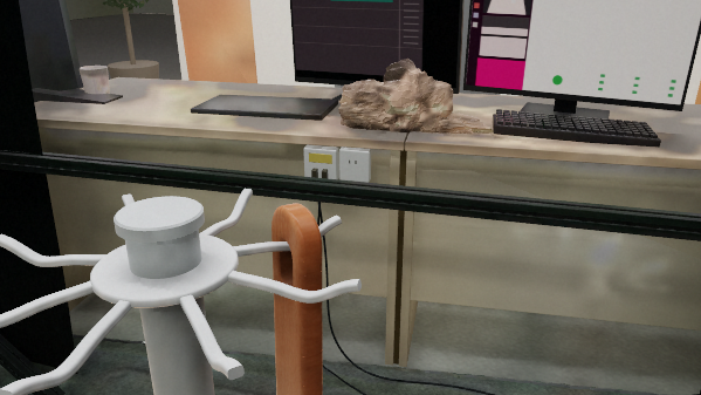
- Which is nearest the camera out of the white utensil rack stand @ [167, 247] and the point at [325, 108]? Answer in a sentence.
- Between the white utensil rack stand @ [167, 247] and the point at [325, 108], the one that comes first in depth is the white utensil rack stand @ [167, 247].
- From where the camera is, is the point at [275, 114] the more distant one compared to the point at [166, 390]? (Y/N)
- Y.
- The point at [12, 268] is it farther from camera than the point at [18, 13]? (Y/N)
- Y.
- What distance separates the point at [320, 382] from the camera? Answer in a sentence.
- The camera is separated from the point at [320, 382] by 0.2m.
- Tell me how far into the scene the point at [23, 322] sits, measured from the camera. Answer in a sentence.
- The z-distance from the camera to the point at [23, 322] is 1.5m.
